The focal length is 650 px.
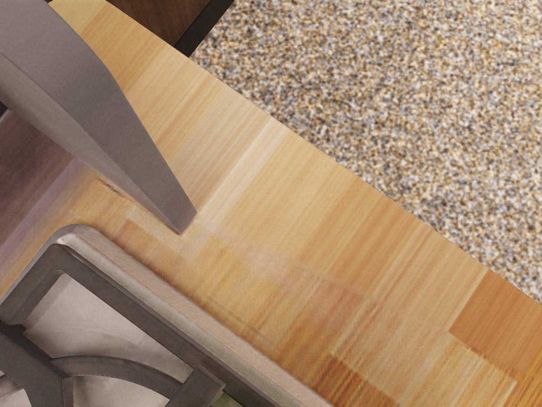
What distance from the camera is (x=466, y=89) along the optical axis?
0.81m

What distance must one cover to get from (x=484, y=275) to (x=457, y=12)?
0.67 m

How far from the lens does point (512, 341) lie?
0.23m

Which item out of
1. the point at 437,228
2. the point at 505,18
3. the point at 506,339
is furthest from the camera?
the point at 505,18

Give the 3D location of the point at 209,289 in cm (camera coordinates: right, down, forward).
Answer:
(-2.2, 3.1, 23.3)

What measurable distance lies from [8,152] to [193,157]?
6.8 centimetres

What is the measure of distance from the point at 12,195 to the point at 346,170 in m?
0.12

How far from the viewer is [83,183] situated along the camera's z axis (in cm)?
23.9

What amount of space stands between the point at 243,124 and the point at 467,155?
1.984 feet

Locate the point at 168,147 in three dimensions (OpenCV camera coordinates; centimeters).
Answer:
(-3.8, -2.1, 24.2)

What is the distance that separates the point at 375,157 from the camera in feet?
2.60

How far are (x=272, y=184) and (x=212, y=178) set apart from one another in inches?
0.87

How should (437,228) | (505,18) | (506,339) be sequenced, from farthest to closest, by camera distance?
(505,18)
(437,228)
(506,339)

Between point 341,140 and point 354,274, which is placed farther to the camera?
point 341,140

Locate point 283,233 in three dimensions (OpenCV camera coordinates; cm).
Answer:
(0.5, 1.1, 23.7)

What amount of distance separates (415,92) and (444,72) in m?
0.05

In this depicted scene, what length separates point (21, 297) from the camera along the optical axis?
0.686 feet

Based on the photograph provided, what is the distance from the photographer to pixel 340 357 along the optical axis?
229 millimetres

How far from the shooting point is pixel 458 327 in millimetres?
232

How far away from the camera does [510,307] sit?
9.19 inches

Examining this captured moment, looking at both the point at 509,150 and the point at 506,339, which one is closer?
the point at 506,339

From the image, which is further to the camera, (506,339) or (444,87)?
(444,87)

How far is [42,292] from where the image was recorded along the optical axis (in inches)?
8.48
